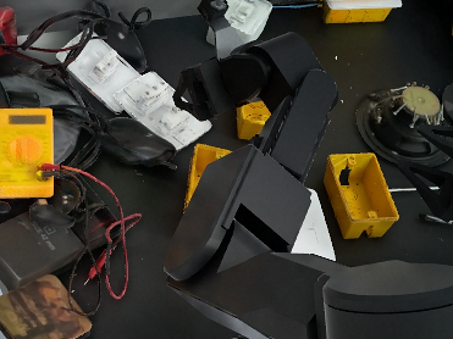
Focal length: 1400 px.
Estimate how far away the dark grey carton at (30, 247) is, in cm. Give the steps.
True size ~ 8.1 cm
Edges: (15, 217), (44, 275)
Apparent size = sqrt((44 - 15)**2 + (275 - 217)**2) = 65 px
Distance from the camera = focal length * true size / apparent size = 1400 * 8.1 / 65 = 174.5 cm
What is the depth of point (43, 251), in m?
1.65
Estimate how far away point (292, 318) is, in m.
1.22
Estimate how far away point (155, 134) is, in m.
1.81
